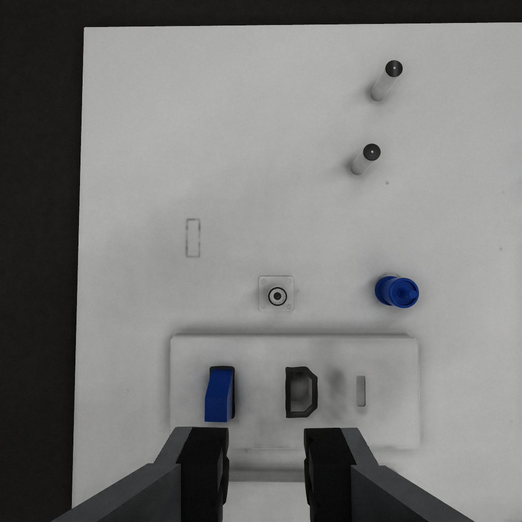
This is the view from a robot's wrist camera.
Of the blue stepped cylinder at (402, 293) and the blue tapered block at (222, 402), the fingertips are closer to the blue tapered block.
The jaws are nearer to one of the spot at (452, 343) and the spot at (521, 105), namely the spot at (452, 343).
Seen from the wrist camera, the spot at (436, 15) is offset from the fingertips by 9.3 centimeters right.
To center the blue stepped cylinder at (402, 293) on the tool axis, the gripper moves 6.0 centimeters right and 4.1 centimeters up.
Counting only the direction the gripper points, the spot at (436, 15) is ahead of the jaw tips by 7.1 centimeters.
